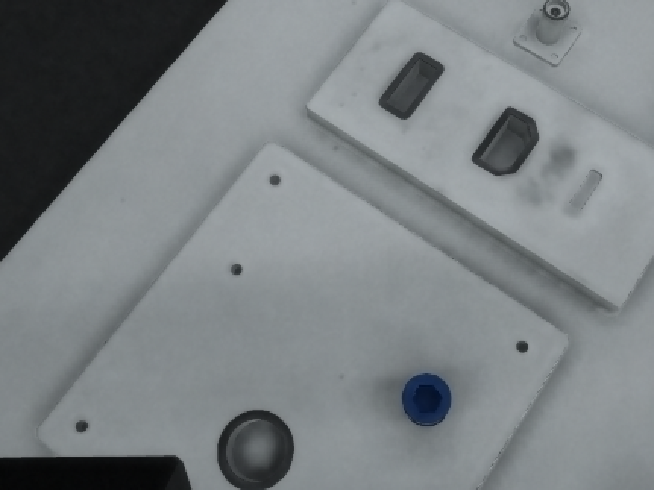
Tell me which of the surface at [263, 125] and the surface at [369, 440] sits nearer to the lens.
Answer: The surface at [369, 440].
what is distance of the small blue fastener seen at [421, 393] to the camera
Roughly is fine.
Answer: 19 centimeters.
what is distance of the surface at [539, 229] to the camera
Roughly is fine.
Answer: 21 centimeters.
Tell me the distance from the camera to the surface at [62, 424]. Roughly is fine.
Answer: 21 centimeters.
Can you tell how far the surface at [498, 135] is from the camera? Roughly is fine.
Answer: 23 centimeters.
